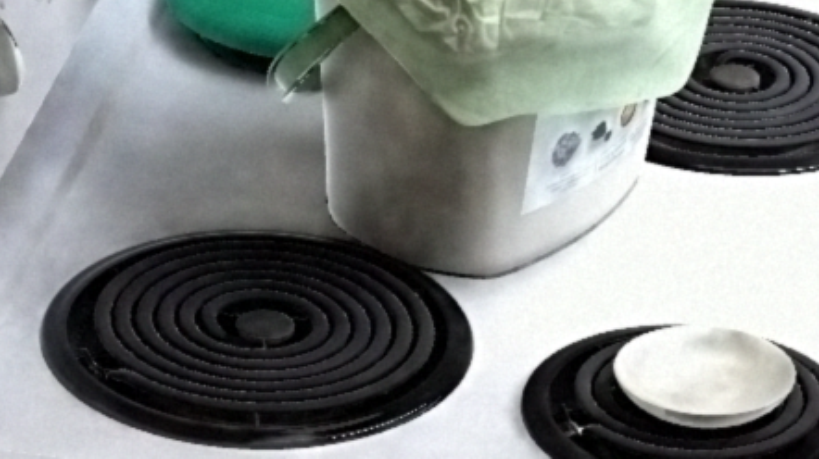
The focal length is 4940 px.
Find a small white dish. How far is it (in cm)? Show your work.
Position in the image: (647, 369)
Opposite edges: (615, 376), (794, 376)
Size in pixels = 794 - 615 = 179 px
True size ≈ 10.1 cm
Depth = focal length × true size / size in pixels = 4940 × 10.1 / 179 = 278.7 cm
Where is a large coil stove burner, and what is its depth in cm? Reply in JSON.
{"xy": [705, 104], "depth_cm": 312.8}
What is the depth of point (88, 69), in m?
3.134
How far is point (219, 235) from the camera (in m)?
2.945
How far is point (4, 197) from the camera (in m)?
2.966
